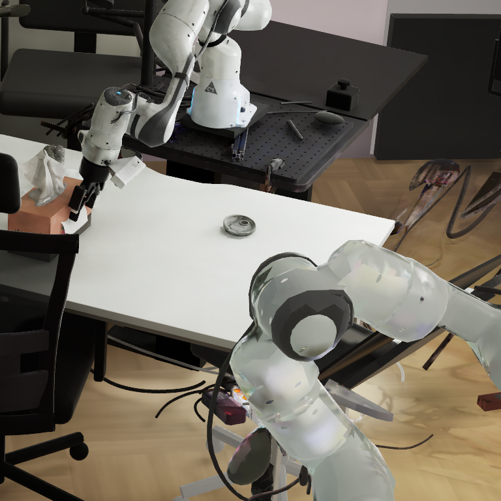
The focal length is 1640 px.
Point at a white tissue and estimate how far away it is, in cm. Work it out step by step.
Pixel: (55, 175)
Endpoints: (30, 159), (53, 191)
Span in pixels = sqrt((53 - 30)^2 + (191 - 159)^2) = 39 px
Actual span ≈ 9.8 cm
Distance from the camera = focal length * actual span / span in pixels = 1640 * 9.8 / 39 = 412.1 cm
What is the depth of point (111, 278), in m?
3.94
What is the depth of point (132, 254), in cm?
406.4
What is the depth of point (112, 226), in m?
4.19
